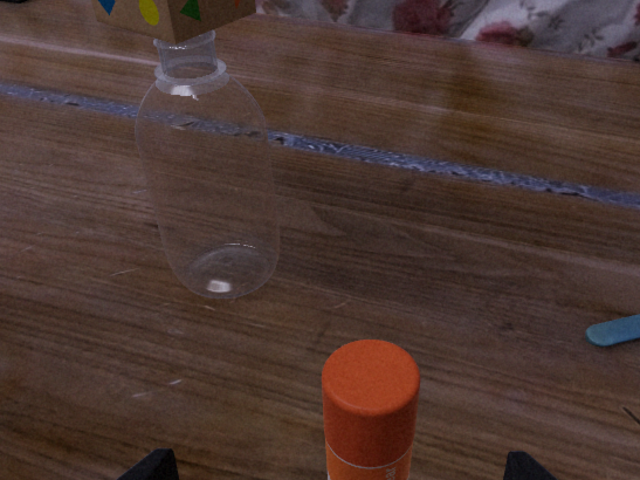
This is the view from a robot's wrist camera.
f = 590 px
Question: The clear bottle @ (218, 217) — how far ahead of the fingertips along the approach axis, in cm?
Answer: approx. 19.3 centimetres

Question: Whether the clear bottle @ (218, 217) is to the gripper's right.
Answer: nope

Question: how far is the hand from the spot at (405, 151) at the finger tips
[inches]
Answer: approx. 15.0 inches

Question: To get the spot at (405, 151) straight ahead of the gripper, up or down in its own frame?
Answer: down

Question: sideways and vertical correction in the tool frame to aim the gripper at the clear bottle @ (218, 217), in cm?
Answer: left 6.5 centimetres; down 2.6 centimetres

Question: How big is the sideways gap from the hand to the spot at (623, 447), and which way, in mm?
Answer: right 121 millimetres

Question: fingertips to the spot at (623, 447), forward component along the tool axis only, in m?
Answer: approx. 0.117 metres

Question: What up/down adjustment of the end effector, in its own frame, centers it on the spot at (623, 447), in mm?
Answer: down 104 millimetres

